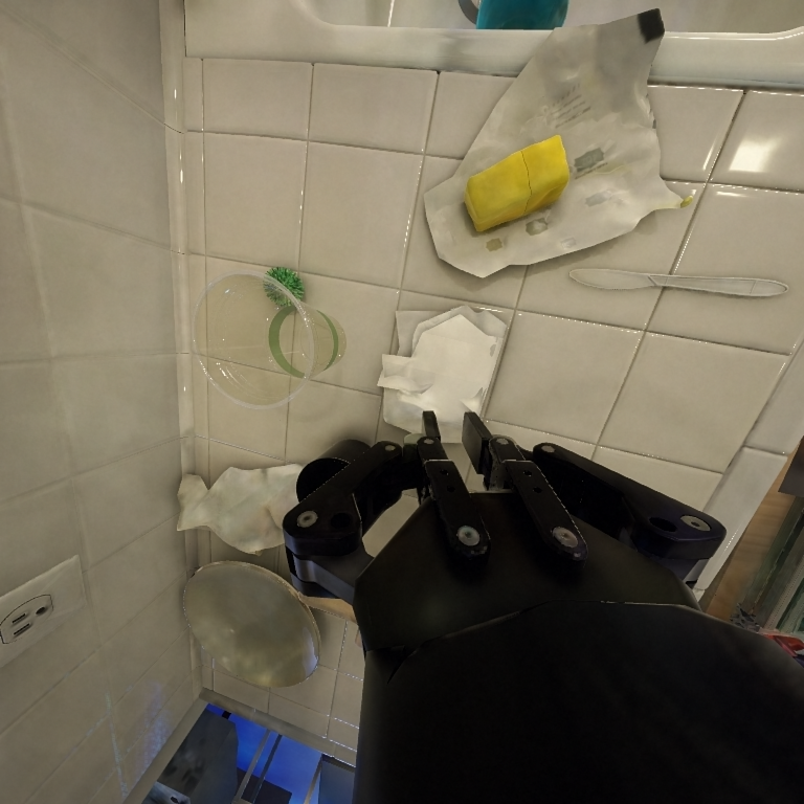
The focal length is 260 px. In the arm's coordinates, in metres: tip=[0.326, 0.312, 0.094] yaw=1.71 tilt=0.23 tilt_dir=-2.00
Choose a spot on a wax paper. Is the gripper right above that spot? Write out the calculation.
Wax paper: pixel (604, 84)
Spot straight below the gripper: (449, 396)
Error right in the image ≈ 0.099 m
Error up in the image ≈ 0.237 m
Image right, in the arm's axes = (cos(yaw), sin(yaw)) = (cos(1.71), sin(1.71)) = (-0.139, 0.990)
Image up, in the arm's axes = (-sin(yaw), cos(yaw)) = (-0.990, -0.139)
Move = error right × image right + error up × image up = 0.099 × (-0.139, 0.990) + 0.237 × (-0.990, -0.139) = (-0.248, 0.065) m
Goal = tip + move = (0.326, 0.312) + (-0.248, 0.065) = (0.078, 0.377) m
Length of the move = √((-0.248)² + 0.065²) = 0.256 m
Lined up (within 0.02 m)? 0.256 ≥ 0.02, so no
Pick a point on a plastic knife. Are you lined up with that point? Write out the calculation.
Plastic knife: pixel (744, 287)
Spot straight below the gripper: (449, 396)
Error right in the image ≈ 0.226 m
Error up in the image ≈ 0.097 m
Image right, in the arm's axes = (cos(yaw), sin(yaw)) = (cos(1.71), sin(1.71)) = (-0.139, 0.990)
Image up, in the arm's axes = (-sin(yaw), cos(yaw)) = (-0.990, -0.139)
Move = error right × image right + error up × image up = 0.226 × (-0.139, 0.990) + 0.097 × (-0.990, -0.139) = (-0.127, 0.210) m
Goal = tip + move = (0.326, 0.312) + (-0.127, 0.210) = (0.199, 0.522) m
Length of the move = √((-0.127)² + 0.210²) = 0.245 m
Lined up (within 0.02 m)? 0.245 ≥ 0.02, so no
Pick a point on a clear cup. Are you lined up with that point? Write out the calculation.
Clear cup: pixel (268, 361)
Spot straight below the gripper: (449, 396)
Error right in the image ≈ -0.168 m
Error up in the image ≈ 0.031 m
Image right, in the arm's axes = (cos(yaw), sin(yaw)) = (cos(1.71), sin(1.71)) = (-0.139, 0.990)
Image up, in the arm's axes = (-sin(yaw), cos(yaw)) = (-0.990, -0.139)
Move = error right × image right + error up × image up = -0.168 × (-0.139, 0.990) + 0.031 × (-0.990, -0.139) = (-0.007, -0.171) m
Goal = tip + move = (0.326, 0.312) + (-0.007, -0.171) = (0.319, 0.141) m
Length of the move = √((-0.007)² + (-0.171)²) = 0.171 m
Lined up (within 0.02 m)? 0.171 ≥ 0.02, so no
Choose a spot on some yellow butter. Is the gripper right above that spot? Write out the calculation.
Yellow butter: pixel (506, 178)
Spot straight below the gripper: (449, 396)
Error right in the image ≈ 0.032 m
Error up in the image ≈ 0.171 m
Image right, in the arm's axes = (cos(yaw), sin(yaw)) = (cos(1.71), sin(1.71)) = (-0.139, 0.990)
Image up, in the arm's axes = (-sin(yaw), cos(yaw)) = (-0.990, -0.139)
Move = error right × image right + error up × image up = 0.032 × (-0.139, 0.990) + 0.171 × (-0.990, -0.139) = (-0.174, 0.008) m
Goal = tip + move = (0.326, 0.312) + (-0.174, 0.008) = (0.152, 0.320) m
Length of the move = √((-0.174)² + 0.008²) = 0.174 m
Lined up (within 0.02 m)? 0.174 ≥ 0.02, so no
